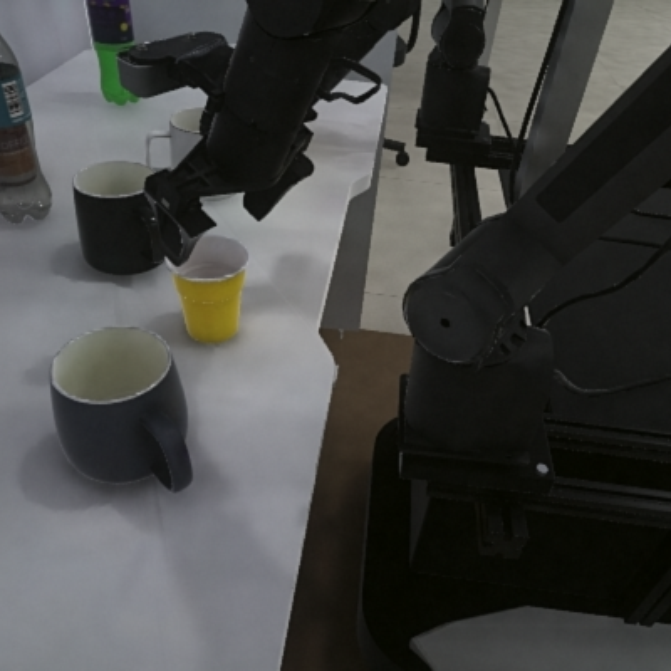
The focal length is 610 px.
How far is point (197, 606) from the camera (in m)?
0.39
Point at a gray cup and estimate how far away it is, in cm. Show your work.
Position in the image: (111, 426)
Edges: (113, 325), (125, 483)
Size in the image = sqrt((125 - 113)**2 + (483 - 325)**2) = 158 px
True size ~ 11.4 cm
Depth = focal length * true size / size in the image = 610 * 11.4 / 158 = 44.0 cm
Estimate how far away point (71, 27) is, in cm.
113.9
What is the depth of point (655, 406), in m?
0.55
